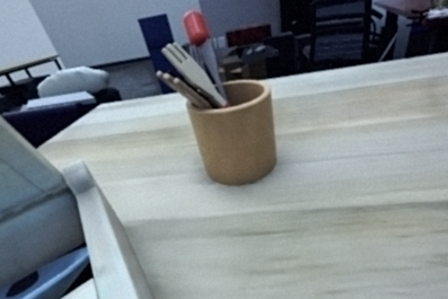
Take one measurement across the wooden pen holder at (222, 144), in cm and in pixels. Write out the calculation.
True span ≈ 7.9 cm
Edge pixels: (226, 82), (241, 185)
Span in pixels = √((241 - 226)² + (185 - 82)²) = 104 px
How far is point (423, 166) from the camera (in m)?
0.148
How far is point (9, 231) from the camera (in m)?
0.104
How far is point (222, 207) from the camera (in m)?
0.148
